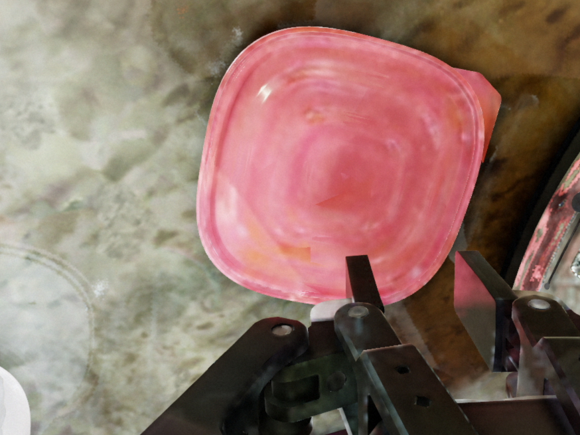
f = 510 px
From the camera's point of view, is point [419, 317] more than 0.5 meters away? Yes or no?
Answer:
no
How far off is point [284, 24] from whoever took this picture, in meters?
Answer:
0.265
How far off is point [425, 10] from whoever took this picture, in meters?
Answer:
0.269
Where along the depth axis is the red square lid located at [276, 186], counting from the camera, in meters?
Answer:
0.287
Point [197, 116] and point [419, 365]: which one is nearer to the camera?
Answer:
point [419, 365]
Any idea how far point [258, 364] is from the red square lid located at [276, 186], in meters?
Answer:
0.189
